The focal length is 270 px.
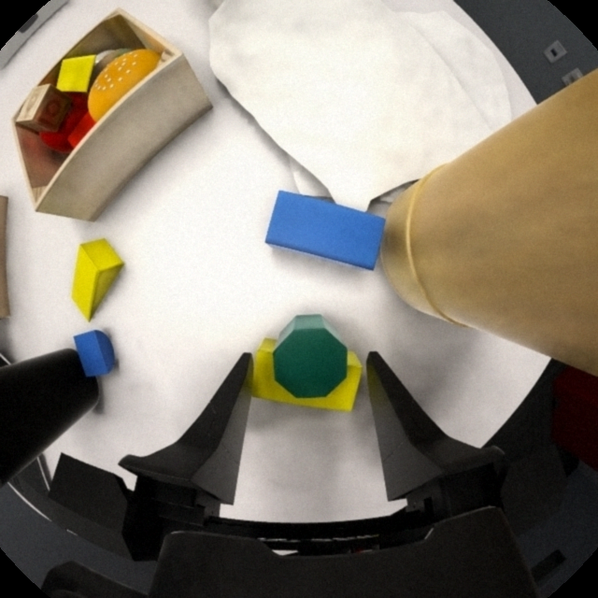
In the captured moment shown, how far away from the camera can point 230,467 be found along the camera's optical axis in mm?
94

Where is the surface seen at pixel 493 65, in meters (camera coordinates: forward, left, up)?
(0.127, -0.173, 0.208)

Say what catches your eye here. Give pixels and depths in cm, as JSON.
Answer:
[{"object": "wooden box", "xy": [73, 178], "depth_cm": 11.3}, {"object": "yellow triangle block", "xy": [87, 291], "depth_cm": 15.8}, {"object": "green octagonal block", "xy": [312, 343], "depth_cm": 13.3}, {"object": "small blue block", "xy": [102, 361], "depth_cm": 16.1}]

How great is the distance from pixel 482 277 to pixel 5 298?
1.295ft

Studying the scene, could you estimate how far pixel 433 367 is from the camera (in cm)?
17.7

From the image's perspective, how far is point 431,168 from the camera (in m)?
0.14

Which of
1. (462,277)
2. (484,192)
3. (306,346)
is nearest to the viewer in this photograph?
(484,192)

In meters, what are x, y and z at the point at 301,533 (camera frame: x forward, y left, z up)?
(0.066, -0.001, -0.078)

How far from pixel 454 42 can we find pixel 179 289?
0.962ft

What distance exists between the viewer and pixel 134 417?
18.4cm

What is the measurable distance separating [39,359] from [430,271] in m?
0.26

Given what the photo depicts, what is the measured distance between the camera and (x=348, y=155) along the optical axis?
135 mm

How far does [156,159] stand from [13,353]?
0.937ft

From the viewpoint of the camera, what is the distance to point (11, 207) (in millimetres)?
162

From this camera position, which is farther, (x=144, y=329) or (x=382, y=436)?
(x=144, y=329)

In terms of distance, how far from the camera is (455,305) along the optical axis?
0.10m

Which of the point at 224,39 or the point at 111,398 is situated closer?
the point at 224,39

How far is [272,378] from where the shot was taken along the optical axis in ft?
0.48
